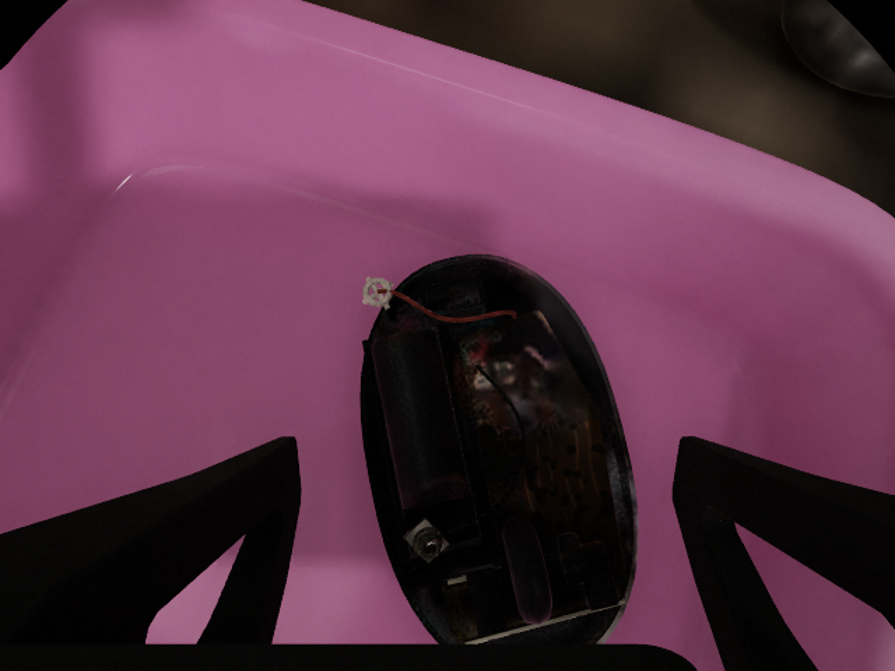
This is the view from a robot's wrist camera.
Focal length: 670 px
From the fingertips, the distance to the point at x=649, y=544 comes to five centimetres.
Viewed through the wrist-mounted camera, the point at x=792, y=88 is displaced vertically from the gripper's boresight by seven centimetres up.
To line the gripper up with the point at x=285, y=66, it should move four centimetres left and seven centimetres up.
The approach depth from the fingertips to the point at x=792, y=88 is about seven centimetres.
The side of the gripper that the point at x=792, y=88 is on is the right.
